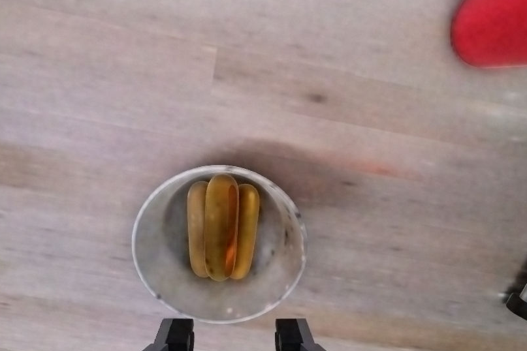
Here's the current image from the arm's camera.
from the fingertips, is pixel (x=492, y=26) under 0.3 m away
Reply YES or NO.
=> YES.
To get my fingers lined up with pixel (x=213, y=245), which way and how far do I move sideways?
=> 0.014 m to the left.
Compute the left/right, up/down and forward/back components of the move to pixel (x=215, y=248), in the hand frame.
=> 0.013 m to the left, 0.022 m up, 0.044 m forward.
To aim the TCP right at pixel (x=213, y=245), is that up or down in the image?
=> Up.
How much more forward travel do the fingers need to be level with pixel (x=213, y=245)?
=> 0.044 m.
